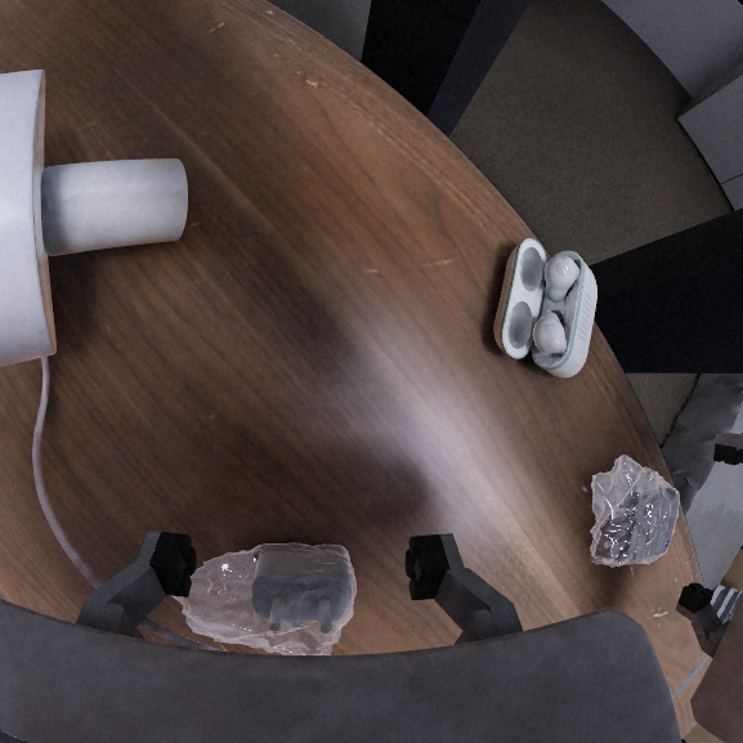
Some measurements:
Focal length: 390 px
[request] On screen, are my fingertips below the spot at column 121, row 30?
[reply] Yes.
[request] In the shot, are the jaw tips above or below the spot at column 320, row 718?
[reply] The jaw tips appear above the spot at column 320, row 718 in the shot.
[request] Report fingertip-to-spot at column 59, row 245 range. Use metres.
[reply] The fingertips are 0.146 m from the spot at column 59, row 245.
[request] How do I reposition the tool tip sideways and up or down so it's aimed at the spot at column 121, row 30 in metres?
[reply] Just 0.129 m to the left and 0.250 m up.
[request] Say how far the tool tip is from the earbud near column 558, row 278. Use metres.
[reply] About 0.158 m from the earbud near column 558, row 278.
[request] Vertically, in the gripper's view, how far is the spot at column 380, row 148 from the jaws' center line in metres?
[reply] Jog 0.137 m up.
